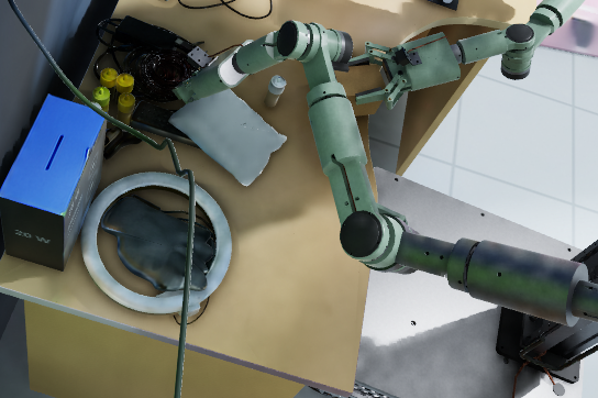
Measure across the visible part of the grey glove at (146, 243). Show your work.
Actual size ≈ 11.8 cm
Endpoints: (132, 273), (163, 212)
Apparent size = sqrt((163 - 132)^2 + (273 - 212)^2) = 68 px
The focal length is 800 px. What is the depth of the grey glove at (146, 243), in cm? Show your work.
Distance = focal length * actual size / apparent size = 800 * 11.8 / 68 = 138.8 cm
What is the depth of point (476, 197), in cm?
246.4
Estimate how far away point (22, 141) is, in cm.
151.1
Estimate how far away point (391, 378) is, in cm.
169.7
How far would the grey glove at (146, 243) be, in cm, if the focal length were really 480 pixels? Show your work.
Distance = focal length * actual size / apparent size = 480 * 11.8 / 68 = 83.3 cm
